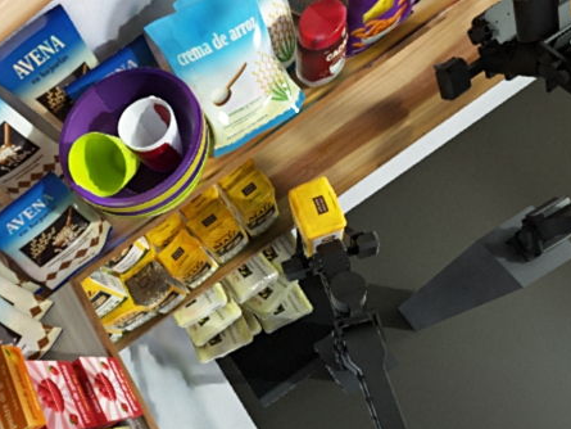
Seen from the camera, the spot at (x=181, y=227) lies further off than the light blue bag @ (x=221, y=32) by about 12 in.
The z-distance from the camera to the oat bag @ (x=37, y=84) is 24 in.
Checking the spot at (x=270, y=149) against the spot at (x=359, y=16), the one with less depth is the spot at (x=359, y=16).
